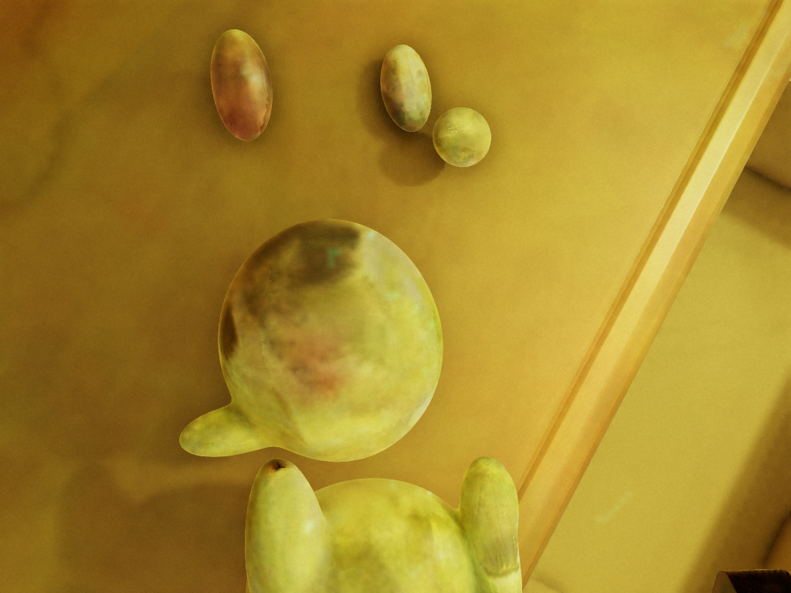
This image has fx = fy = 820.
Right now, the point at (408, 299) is 5.5 cm from the gripper tips.
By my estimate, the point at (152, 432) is 20.4 cm from the camera.
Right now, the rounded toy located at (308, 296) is 5.3 cm from the gripper tips.
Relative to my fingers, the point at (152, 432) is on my left.
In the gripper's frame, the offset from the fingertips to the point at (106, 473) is 6.6 cm to the left, 5.8 cm down and 8.8 cm forward.
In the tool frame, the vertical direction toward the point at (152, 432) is down.
